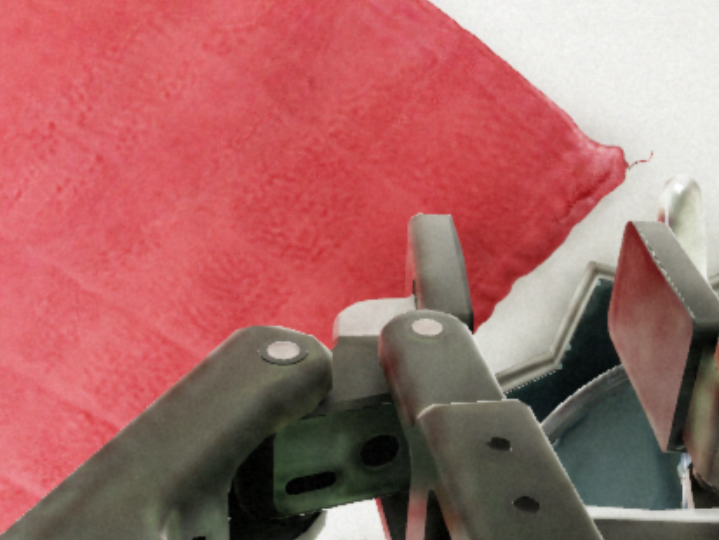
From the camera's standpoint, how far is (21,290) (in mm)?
260

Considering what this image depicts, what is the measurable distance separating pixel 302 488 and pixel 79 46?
14.9 centimetres

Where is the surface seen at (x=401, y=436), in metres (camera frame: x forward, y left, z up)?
(0.122, -0.005, -0.021)

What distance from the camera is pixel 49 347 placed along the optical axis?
268 mm

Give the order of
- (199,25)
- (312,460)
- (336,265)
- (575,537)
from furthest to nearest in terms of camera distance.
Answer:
(336,265), (199,25), (312,460), (575,537)

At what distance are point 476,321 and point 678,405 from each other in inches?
5.16

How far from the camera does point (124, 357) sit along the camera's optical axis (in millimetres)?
270

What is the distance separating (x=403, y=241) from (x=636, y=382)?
110 millimetres

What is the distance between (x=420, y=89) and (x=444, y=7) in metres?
0.020

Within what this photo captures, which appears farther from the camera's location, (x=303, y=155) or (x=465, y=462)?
(x=303, y=155)

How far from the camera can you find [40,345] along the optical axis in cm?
26.8

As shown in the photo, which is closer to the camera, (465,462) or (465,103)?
(465,462)

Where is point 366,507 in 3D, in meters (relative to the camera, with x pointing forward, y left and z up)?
(0.303, -0.002, -0.074)

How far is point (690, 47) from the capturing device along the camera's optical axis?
0.239 metres

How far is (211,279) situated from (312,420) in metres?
0.150

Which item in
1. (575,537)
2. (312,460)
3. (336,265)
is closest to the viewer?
(575,537)

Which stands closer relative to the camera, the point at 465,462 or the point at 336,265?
the point at 465,462

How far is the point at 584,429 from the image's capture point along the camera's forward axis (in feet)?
0.894

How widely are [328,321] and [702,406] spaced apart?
14.7 centimetres

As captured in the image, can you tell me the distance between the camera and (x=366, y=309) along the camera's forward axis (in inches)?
5.42

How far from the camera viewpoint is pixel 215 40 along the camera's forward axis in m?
0.232

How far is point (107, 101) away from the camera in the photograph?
0.778 feet

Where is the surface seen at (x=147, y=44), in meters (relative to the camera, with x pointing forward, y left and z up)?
(0.231, 0.050, 0.054)
